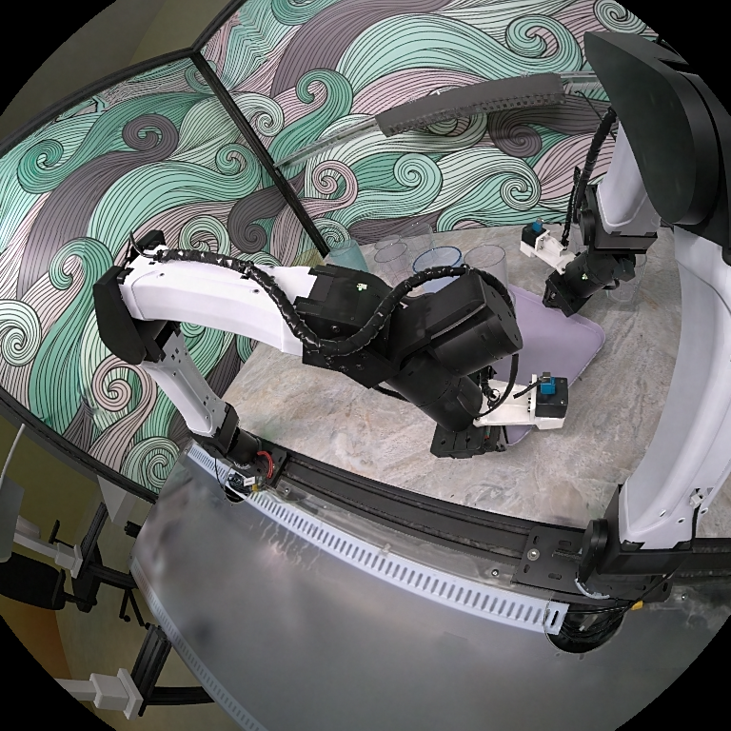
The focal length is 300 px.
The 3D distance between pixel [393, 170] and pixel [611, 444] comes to 33.2 inches.
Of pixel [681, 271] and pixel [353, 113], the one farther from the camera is pixel [353, 113].
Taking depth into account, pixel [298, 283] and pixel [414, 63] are 28.0 inches apart.
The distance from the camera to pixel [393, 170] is 29.7 inches.
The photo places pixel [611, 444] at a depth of 11.6 inches.
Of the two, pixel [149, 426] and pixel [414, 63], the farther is pixel [149, 426].
